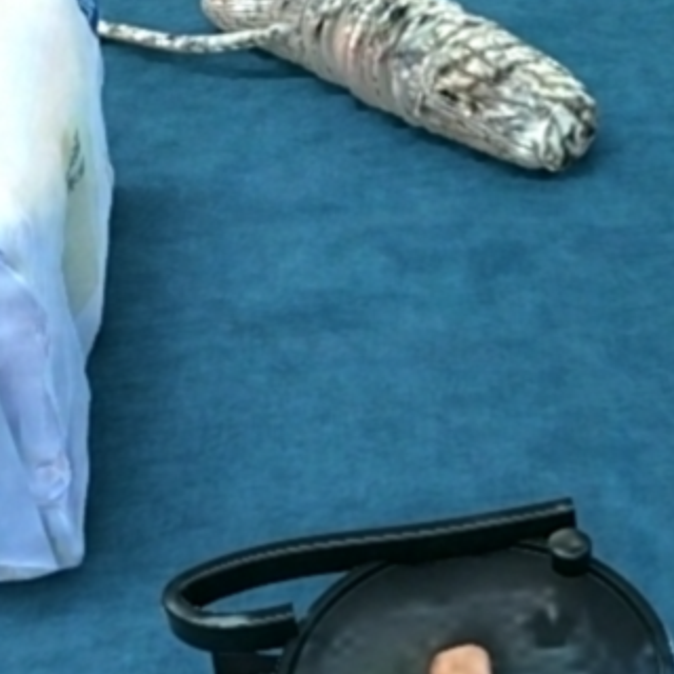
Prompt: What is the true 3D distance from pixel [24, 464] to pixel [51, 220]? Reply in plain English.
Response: The Euclidean distance from pixel [24, 464] to pixel [51, 220] measures 6.8 centimetres.

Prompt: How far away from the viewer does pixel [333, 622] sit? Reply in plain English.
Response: The estimated depth of pixel [333, 622] from the camera is 28.9 centimetres.

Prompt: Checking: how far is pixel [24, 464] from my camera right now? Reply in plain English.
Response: The camera is separated from pixel [24, 464] by 35.8 centimetres.

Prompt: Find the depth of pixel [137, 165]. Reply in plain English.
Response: In this image, the depth of pixel [137, 165] is roughly 56.1 centimetres.

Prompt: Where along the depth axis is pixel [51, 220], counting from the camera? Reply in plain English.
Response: Along the camera's viewing axis, pixel [51, 220] is 38.0 centimetres out.

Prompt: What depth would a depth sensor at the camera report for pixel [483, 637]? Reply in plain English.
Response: The z-distance from the camera to pixel [483, 637] is 28.0 centimetres.

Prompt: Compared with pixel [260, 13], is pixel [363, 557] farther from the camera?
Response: No

